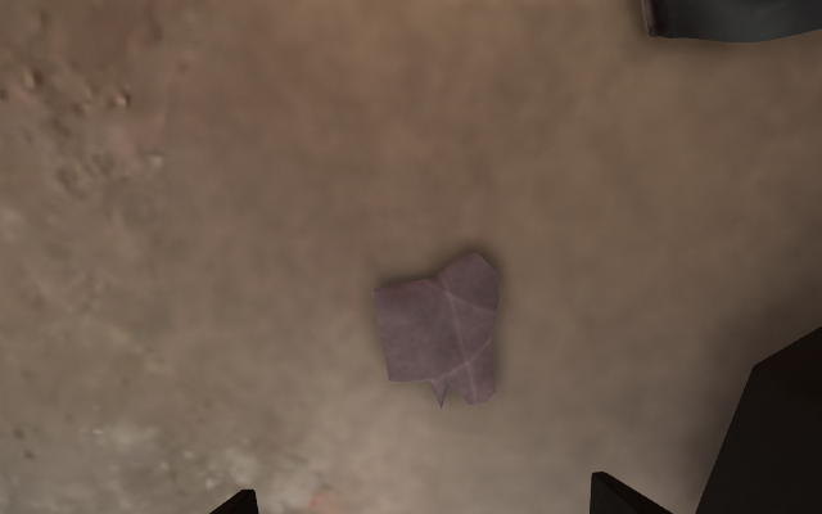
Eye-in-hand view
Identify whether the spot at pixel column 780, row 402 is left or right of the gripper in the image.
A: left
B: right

B

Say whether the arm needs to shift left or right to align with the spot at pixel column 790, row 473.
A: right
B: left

A

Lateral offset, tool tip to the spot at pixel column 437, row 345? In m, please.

Right by 0.009 m.

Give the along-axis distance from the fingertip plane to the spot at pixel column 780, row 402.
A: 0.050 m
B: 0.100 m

A

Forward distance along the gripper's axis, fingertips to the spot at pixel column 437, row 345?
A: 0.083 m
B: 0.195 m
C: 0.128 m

A

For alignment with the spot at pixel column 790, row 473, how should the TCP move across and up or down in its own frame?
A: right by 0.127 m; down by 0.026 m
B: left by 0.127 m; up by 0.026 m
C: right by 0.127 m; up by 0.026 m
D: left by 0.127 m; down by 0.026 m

A

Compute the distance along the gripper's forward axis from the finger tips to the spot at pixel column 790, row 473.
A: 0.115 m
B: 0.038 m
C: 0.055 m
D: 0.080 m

B

